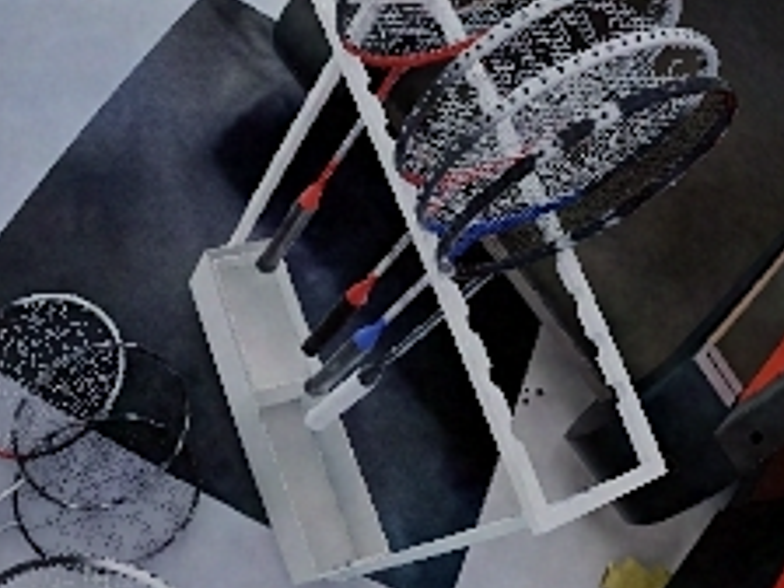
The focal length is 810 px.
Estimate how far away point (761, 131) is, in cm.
139.2
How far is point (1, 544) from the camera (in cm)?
88.5
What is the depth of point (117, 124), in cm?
118.3
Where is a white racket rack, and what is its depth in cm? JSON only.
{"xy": [334, 540], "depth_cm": 106.0}
